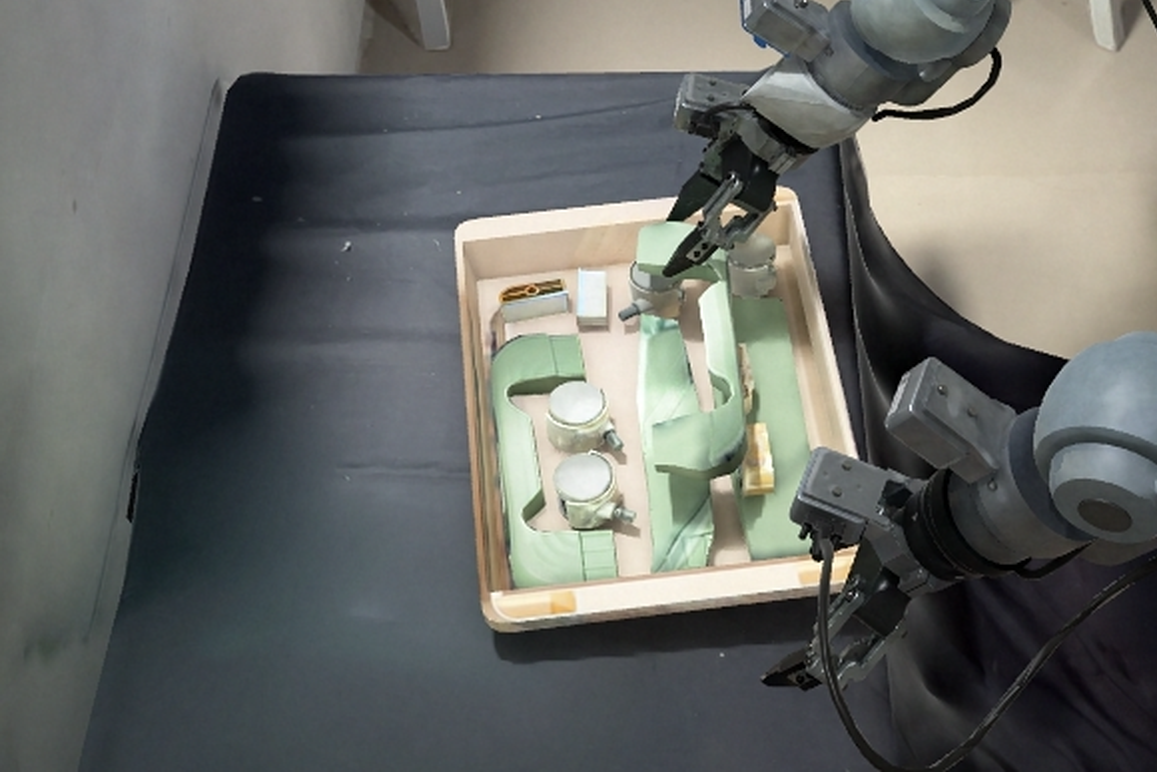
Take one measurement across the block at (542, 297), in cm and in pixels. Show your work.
Actual span ≈ 5.6 cm
Endpoints: (500, 306), (568, 293)
Apparent span = sqrt((568 - 500)^2 + (306 - 293)^2) = 69 px
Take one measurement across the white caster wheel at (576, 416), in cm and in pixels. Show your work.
Actual span ≈ 4.9 cm
Endpoints: (546, 418), (610, 414)
Apparent span = sqrt((610 - 546)^2 + (418 - 414)^2) = 64 px
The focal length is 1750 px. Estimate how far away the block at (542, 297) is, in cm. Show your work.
Distance from the camera = focal length * actual span / apparent span = 1750 * 5.6 / 69 = 142.0 cm
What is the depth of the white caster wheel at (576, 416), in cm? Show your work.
Distance from the camera = focal length * actual span / apparent span = 1750 * 4.9 / 64 = 134.0 cm
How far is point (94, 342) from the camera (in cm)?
131.2
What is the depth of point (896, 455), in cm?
154.4
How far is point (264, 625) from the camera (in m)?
1.259
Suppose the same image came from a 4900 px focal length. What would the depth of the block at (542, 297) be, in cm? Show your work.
Distance from the camera = focal length * actual span / apparent span = 4900 * 5.6 / 69 = 397.7 cm
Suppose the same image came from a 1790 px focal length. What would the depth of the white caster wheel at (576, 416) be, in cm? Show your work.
Distance from the camera = focal length * actual span / apparent span = 1790 * 4.9 / 64 = 137.0 cm
